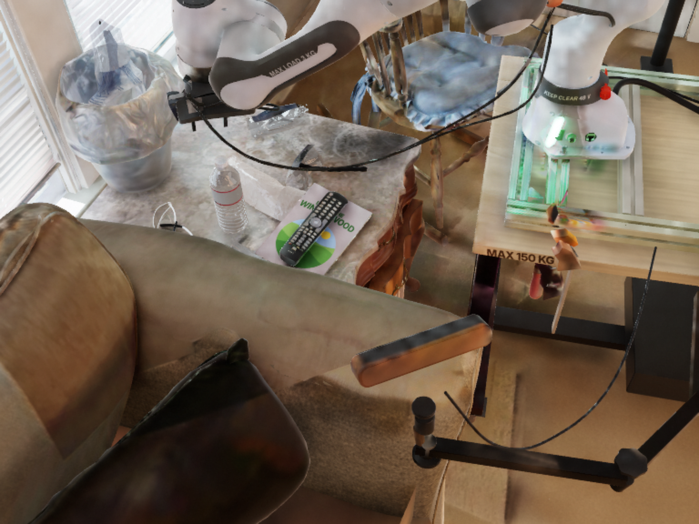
Operator: How distant is the clear water bottle at (226, 201) from the wooden chair at (392, 27)?
Robot: It comes to 2.2 feet.
Operator: Which sits closer to the camera, point (364, 78) or the wooden chair at (392, 27), in this frame?
Robot: It's the wooden chair at (392, 27).
Operator: quick q: the clear water bottle at (226, 201) under 10 feet from the cam? (yes/no)
Robot: yes
